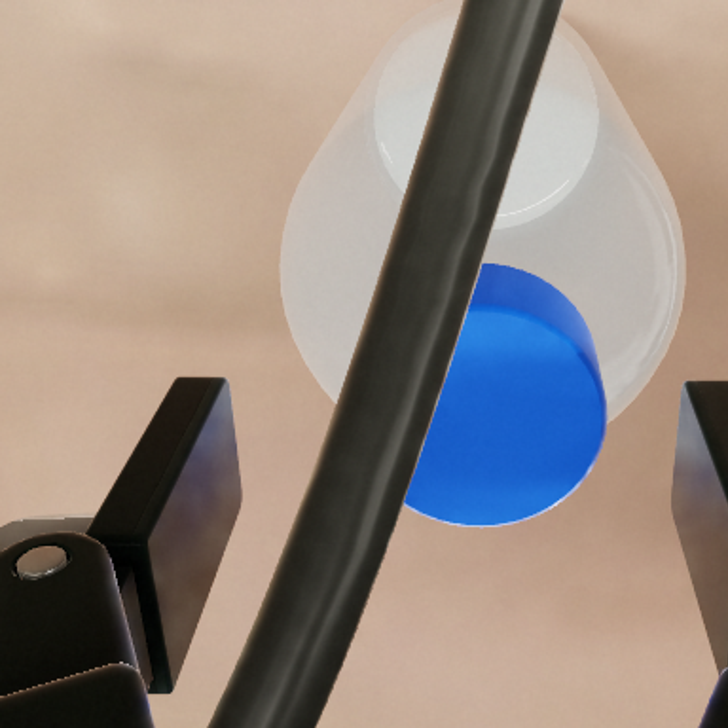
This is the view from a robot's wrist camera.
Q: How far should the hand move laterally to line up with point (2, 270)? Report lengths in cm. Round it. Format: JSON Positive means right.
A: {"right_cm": -17}
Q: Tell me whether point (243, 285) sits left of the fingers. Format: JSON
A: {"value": true}
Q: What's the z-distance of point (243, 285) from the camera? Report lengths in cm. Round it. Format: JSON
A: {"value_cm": 36}
